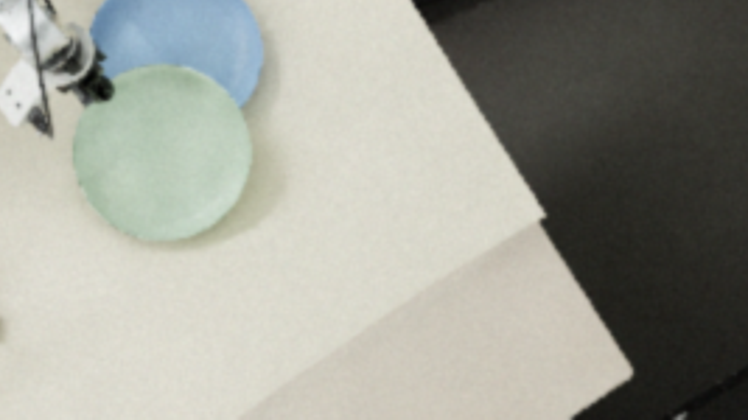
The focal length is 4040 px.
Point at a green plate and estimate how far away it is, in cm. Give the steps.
Position in the image: (152, 144)
Edge pixels: (73, 152), (252, 152)
Span in the image = 252 - 73 = 179 px
Actual span: about 19.1 cm
Distance from the camera = focal length * actual span / span in the image = 4040 * 19.1 / 179 = 431.1 cm
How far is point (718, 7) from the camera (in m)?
5.272
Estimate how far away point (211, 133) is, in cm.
433.8
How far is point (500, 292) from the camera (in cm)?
435.1
